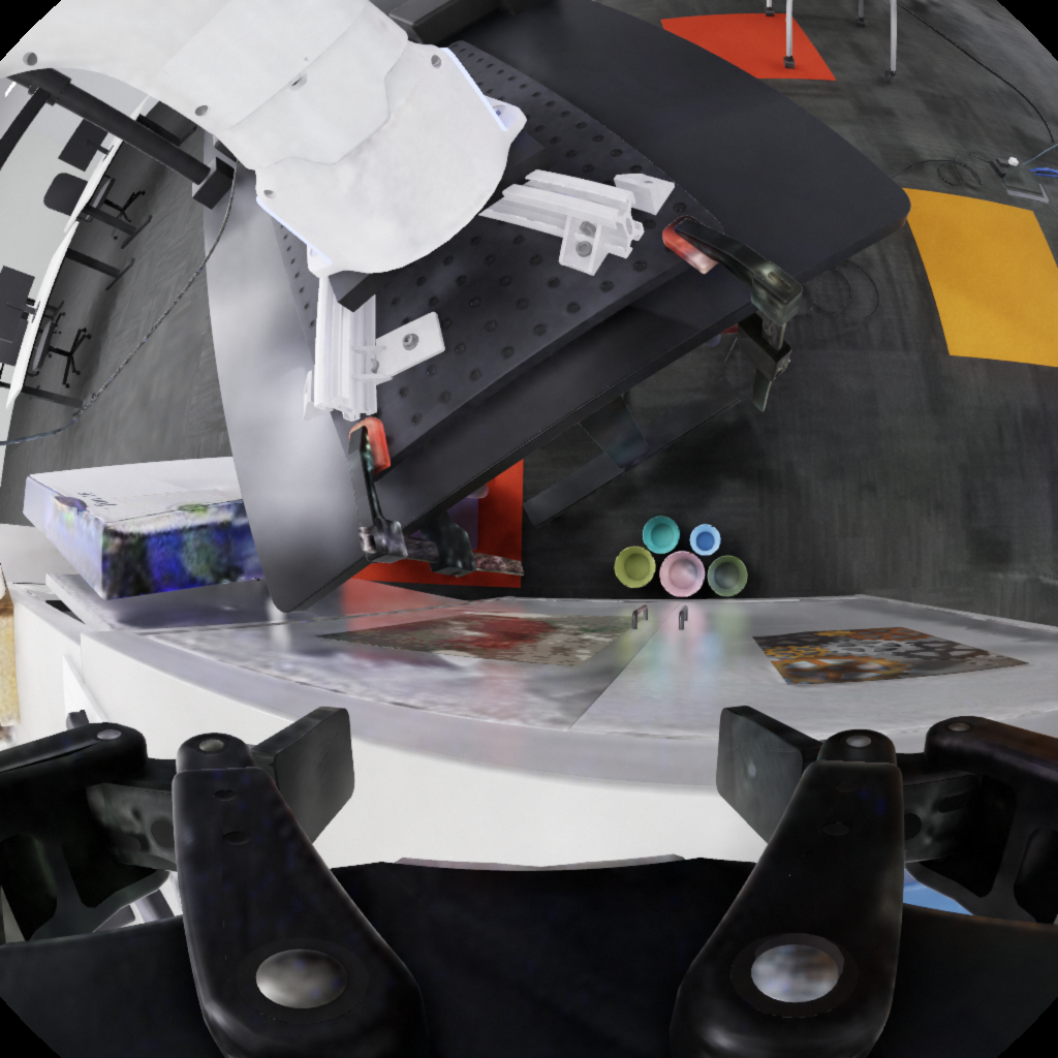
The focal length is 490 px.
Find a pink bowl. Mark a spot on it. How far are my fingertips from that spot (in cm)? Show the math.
Where the fingertips would meet: at (533, 738), depth ≈ 11.4 cm
Pink bowl: at (687, 572), depth ≈ 113.2 cm
Forward = object depth − fingertip depth = 113.2 − 11.4 = 101.8 cm
Right of the fingertips ≈ 38.2 cm
Down from the fingertips ≈ 5.4 cm
Total distance = √(forward² + right² + down²) = √(101.8² + 38.2² + 5.4²) = 108.9 cm
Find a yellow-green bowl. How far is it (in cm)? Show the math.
Location: (640, 570)
Opposite edges: (634, 546), (634, 587)
Size in the image = 587 − 546 = 41 px
True size ≈ 9.9 cm
Distance = focal length × true size ÷ size in the image = 490 × 9.9 ÷ 41 = 118.3 cm
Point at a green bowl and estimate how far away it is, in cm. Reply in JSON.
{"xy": [735, 574], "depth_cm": 108.9}
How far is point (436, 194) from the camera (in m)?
0.228
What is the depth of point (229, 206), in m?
0.464
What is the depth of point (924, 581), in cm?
91.0
